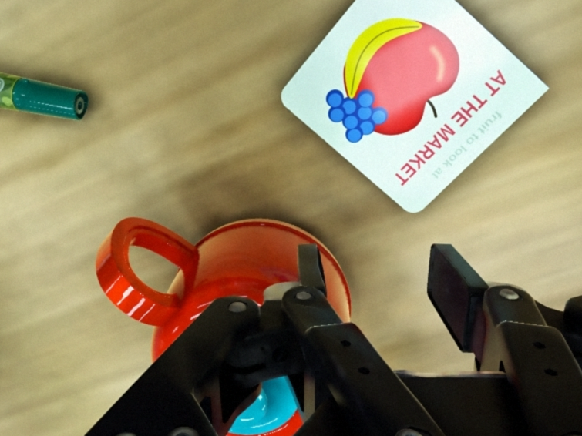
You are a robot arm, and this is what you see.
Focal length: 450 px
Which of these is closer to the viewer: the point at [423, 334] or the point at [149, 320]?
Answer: The point at [149, 320].
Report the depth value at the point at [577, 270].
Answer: Around 271mm.
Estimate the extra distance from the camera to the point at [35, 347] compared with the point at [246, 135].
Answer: Around 56mm.
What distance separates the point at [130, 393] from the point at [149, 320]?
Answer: Around 119mm.
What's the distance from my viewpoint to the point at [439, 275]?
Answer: Around 163mm.
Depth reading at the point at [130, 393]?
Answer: Around 87mm.
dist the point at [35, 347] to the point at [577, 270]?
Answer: Around 355mm.
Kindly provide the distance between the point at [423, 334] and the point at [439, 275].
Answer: Around 141mm.
